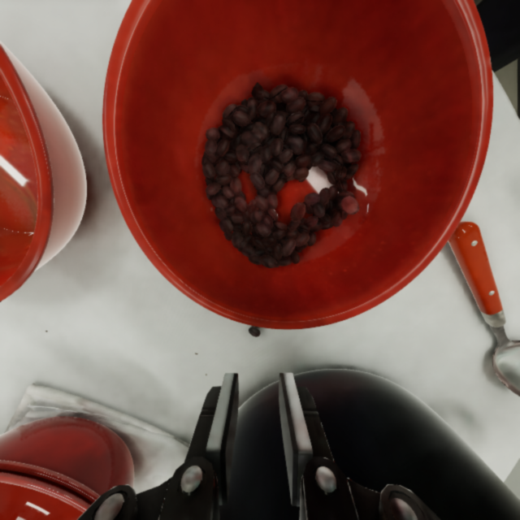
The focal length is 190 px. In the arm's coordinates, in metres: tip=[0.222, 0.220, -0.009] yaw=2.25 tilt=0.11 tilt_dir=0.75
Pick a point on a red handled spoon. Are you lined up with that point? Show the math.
Red handled spoon: at (507, 367)
Going straight down, the gripper lands at: (259, 316)
Offset right in the picture ≈ 0.230 m
Offset up in the picture ≈ -0.051 m
Picture right, in the arm's axes = (cos(yaw), sin(yaw)) = (cos(2.25), sin(2.25)) = (-0.628, 0.778)
Picture up, in the arm's axes = (-sin(yaw), cos(yaw)) = (-0.778, -0.628)
Move = offset right · picture right + offset up · picture up = 0.230 · (-0.628, 0.778) + (-0.051) · (-0.778, -0.628) = (-0.105, 0.211) m
New position = tip + move = (0.222, 0.220) + (-0.105, 0.211) = (0.117, 0.431) m
Length of the move = √((-0.105)² + 0.211²) = 0.236 m
Lined up (within 0.02 m)? 0.236 ≥ 0.02, so no
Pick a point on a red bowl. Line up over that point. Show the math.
Red bowl: at (432, 101)
Going straight down, the gripper lands at: (259, 316)
Offset right in the picture ≈ 0.081 m
Offset up in the picture ≈ 0.138 m
Picture right, in the arm's axes = (cos(yaw), sin(yaw)) = (cos(2.25), sin(2.25)) = (-0.628, 0.778)
Picture up, in the arm's axes = (-sin(yaw), cos(yaw)) = (-0.778, -0.628)
Move = offset right · picture right + offset up · picture up = 0.081 · (-0.628, 0.778) + 0.138 · (-0.778, -0.628) = (-0.158, -0.024) m
New position = tip + move = (0.222, 0.220) + (-0.158, -0.024) = (0.064, 0.196) m
Length of the move = √((-0.158)² + (-0.024)²) = 0.160 m
Lined up to begin with (within 0.02 m)? 0.160 ≥ 0.02, so no
